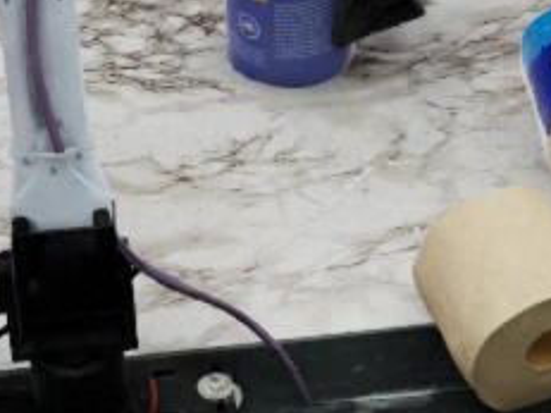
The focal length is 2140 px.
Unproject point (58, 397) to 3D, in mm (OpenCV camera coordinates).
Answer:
(-140, 124, 1404)

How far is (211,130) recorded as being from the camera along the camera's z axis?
1.681 m

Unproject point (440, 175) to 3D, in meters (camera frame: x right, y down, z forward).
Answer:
(0.125, -0.024, 1.628)

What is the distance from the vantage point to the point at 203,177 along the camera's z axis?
64.50 inches

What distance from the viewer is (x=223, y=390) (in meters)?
1.450

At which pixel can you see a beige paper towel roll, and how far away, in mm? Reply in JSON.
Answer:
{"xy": [483, 280], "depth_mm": 1406}

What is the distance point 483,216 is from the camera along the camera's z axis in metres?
1.438

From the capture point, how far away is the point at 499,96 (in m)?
1.697

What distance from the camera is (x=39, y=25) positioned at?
132.9 centimetres

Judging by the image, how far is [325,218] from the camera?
62.89 inches

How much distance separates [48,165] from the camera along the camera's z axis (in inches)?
53.20
